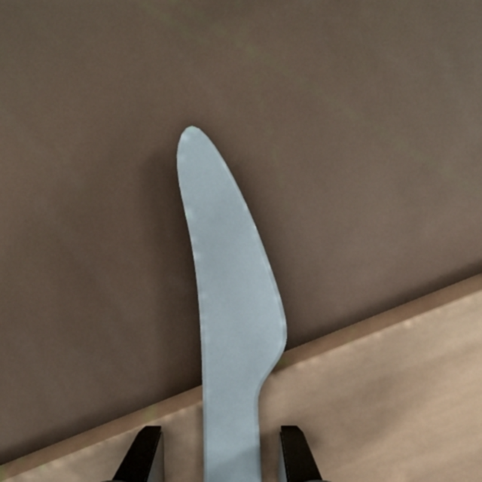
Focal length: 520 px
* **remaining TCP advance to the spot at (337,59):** 15 millimetres
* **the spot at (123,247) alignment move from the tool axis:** 33 millimetres to the left / 68 millimetres up
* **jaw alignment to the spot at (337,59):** 38 millimetres to the right / 129 millimetres up
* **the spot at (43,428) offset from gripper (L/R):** 64 millimetres to the left
